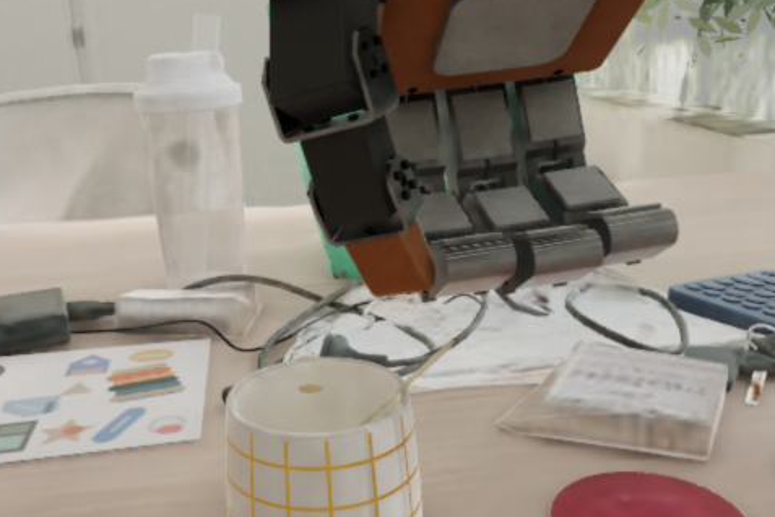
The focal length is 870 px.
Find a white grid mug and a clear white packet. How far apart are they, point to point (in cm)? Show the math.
White grid mug: pixel (312, 508), depth: about 35.2 cm
Clear white packet: pixel (694, 392), depth: about 48.8 cm
Offset in the image plane: about 21.6 cm
Depth offset = 48.8 - 35.2 = 13.6 cm
Distance = sqrt(offset in the image plane^2 + depth offset^2) = sqrt(21.6^2 + 13.6^2) = 25.5 cm
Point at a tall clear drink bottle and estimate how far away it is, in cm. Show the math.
Location: (197, 195)
Edge pixels: (154, 201), (243, 194)
Size in the image = sqrt((243 - 154)^2 + (201 - 194)^2) = 89 px
Actual size: about 7.7 cm
Distance = focal length * actual size / size in the image = 870 * 7.7 / 89 = 75.3 cm
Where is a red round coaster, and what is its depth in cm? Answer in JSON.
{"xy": [627, 506], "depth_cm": 41.7}
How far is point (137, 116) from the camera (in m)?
1.182
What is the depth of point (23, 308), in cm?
68.7
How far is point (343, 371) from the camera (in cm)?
41.9
